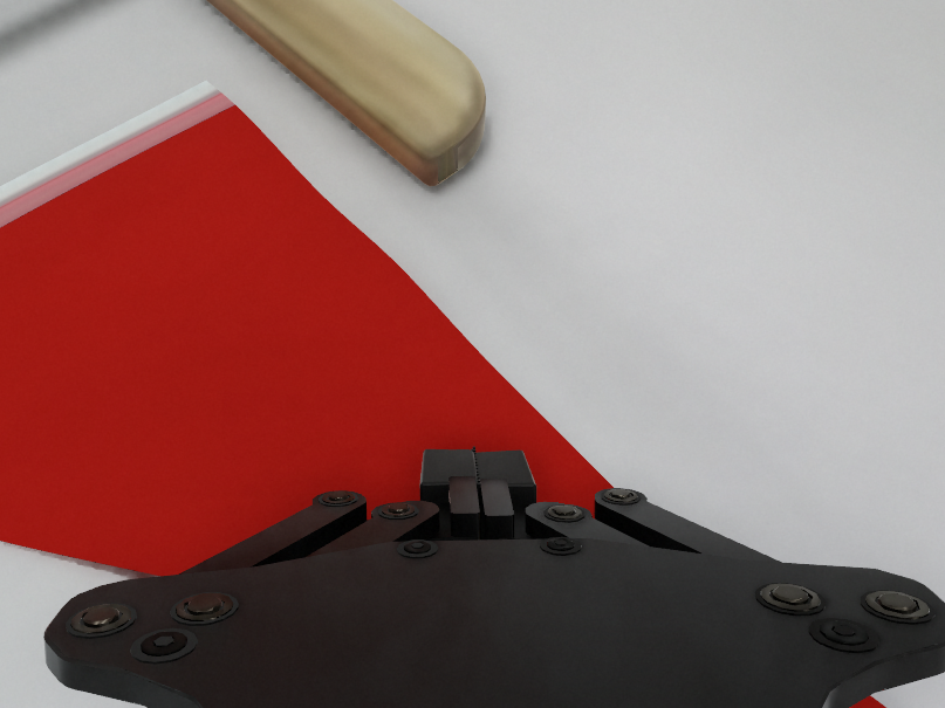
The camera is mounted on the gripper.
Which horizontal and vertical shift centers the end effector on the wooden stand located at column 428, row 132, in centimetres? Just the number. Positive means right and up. (-0.8, 5.9)
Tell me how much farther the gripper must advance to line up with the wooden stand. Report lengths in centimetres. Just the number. 5.0
